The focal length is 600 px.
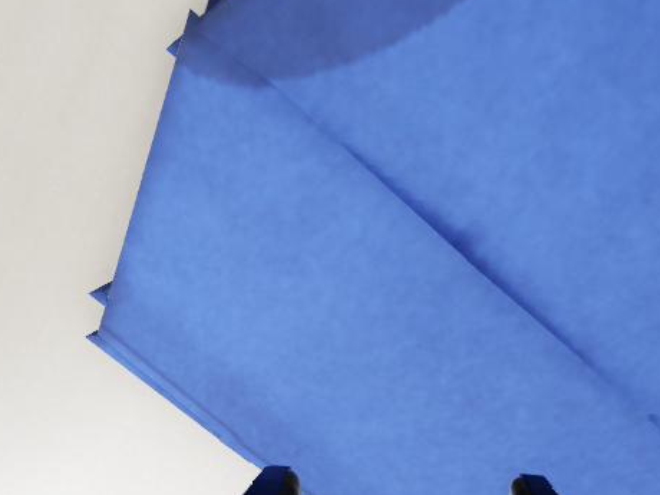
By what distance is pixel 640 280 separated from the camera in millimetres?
116

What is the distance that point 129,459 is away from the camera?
207 millimetres

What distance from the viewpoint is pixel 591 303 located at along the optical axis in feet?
0.40

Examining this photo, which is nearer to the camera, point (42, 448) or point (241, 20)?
point (241, 20)

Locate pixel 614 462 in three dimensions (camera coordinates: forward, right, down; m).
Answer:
(0.130, 0.066, 0.050)

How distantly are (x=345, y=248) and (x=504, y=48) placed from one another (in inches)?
2.04

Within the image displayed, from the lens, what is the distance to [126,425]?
20.1 cm

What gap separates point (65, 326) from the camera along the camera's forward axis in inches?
7.53

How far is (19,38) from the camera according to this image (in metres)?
0.16

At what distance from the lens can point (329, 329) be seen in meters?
0.14

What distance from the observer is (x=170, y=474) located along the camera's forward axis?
0.20m

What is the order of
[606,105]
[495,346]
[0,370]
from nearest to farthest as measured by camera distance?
[606,105] → [495,346] → [0,370]

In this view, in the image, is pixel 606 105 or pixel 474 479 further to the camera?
pixel 474 479

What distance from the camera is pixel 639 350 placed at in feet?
0.40

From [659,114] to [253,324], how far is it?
9.9 cm

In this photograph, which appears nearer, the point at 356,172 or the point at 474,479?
the point at 356,172

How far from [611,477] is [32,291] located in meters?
0.17

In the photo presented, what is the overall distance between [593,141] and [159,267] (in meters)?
0.10

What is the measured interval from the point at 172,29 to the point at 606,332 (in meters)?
0.12

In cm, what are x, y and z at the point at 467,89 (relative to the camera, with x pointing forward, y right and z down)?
(11.3, 2.7, -3.0)

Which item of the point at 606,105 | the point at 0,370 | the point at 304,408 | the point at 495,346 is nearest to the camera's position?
the point at 606,105

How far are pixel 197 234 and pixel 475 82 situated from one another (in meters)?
0.07

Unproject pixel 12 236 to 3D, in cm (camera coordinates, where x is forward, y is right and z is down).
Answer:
(18.3, -8.8, -0.3)
